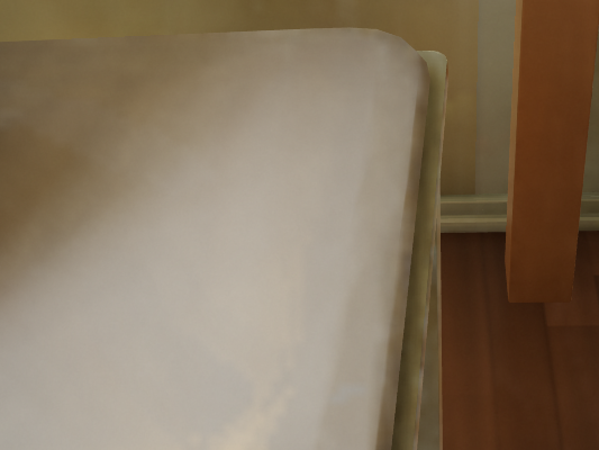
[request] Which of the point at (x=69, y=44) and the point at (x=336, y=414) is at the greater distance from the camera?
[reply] The point at (x=69, y=44) is farther.
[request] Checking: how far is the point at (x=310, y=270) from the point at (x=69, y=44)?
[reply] They're about 246 millimetres apart.
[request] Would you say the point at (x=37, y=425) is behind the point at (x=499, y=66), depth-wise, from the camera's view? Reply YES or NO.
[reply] NO.
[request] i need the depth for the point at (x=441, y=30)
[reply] Roughly 1080 millimetres.
